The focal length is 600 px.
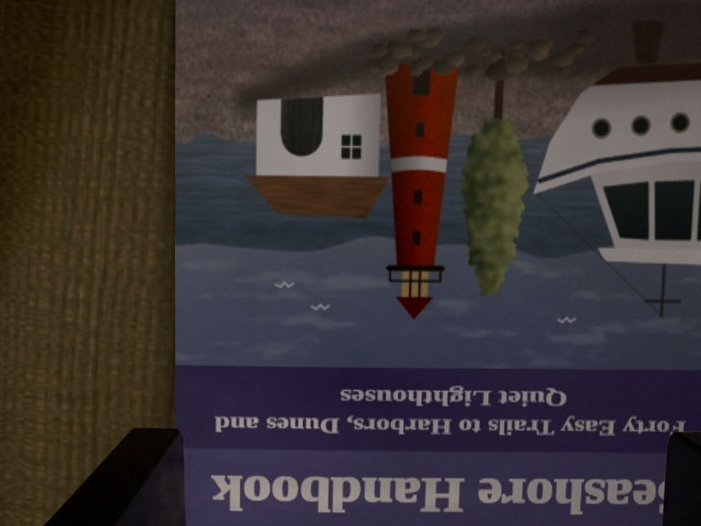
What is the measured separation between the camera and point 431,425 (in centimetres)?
16.6

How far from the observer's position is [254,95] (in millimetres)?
157

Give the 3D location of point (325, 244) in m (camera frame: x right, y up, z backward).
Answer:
(-0.007, 0.005, -0.161)

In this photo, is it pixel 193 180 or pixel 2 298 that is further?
pixel 2 298

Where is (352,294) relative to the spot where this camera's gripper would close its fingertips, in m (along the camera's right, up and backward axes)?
(-0.010, 0.024, -0.070)

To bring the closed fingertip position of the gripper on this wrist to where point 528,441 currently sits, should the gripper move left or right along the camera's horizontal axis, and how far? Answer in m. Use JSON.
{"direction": "right", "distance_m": 0.039}

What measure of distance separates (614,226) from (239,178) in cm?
10.2

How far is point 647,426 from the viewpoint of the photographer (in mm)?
168

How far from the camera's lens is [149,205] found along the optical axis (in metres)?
0.176

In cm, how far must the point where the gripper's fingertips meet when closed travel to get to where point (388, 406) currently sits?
7.3

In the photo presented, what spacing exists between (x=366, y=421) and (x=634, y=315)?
0.261 ft

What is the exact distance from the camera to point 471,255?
16.2 centimetres

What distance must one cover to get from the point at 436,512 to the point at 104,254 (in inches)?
4.77

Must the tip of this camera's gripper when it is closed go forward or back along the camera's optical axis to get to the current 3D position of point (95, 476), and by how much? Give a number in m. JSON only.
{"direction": "back", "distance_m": 0.024}

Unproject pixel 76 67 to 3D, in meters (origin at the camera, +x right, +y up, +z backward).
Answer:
(-0.080, 0.057, -0.174)

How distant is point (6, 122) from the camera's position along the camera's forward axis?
6.97 inches

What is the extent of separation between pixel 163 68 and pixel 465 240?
0.325ft

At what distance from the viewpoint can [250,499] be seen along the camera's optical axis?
0.166 m

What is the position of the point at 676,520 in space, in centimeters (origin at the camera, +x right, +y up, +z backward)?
(4.4, -3.5, -8.1)

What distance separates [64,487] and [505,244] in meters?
0.149

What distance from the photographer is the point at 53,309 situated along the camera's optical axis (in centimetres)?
17.9

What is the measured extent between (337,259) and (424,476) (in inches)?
2.56

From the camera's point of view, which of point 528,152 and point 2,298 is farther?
point 2,298

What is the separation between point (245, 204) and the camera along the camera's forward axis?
160mm
